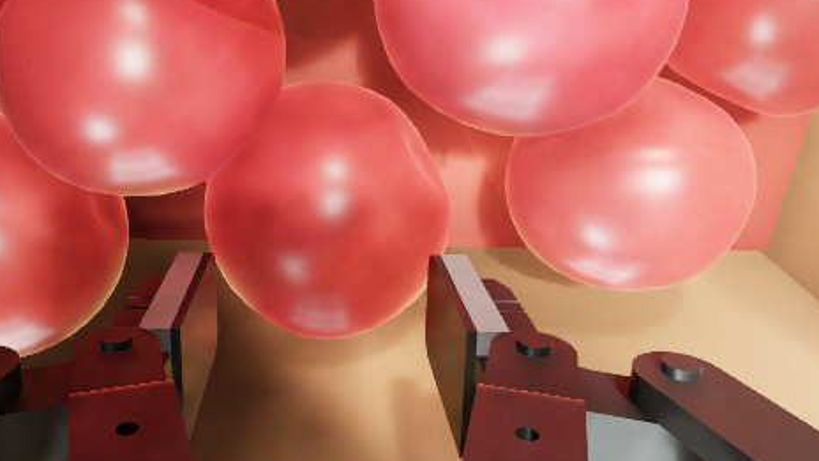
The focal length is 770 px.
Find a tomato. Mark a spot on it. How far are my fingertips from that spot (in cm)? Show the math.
Where the fingertips would meet: pixel (321, 308), depth ~ 15.1 cm
Tomato: pixel (350, 198), depth ~ 16.9 cm
Forward = object depth - fingertip depth = 16.9 - 15.1 = 1.8 cm
Right of the fingertips ~ 0.7 cm
Down from the fingertips ~ -2.1 cm
Total distance = sqrt(forward**2 + right**2 + down**2) = sqrt(1.8**2 + 0.7**2 + (-2.1)**2) = 2.9 cm
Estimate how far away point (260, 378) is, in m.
0.19
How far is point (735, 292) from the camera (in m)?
0.22
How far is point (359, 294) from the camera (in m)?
0.17
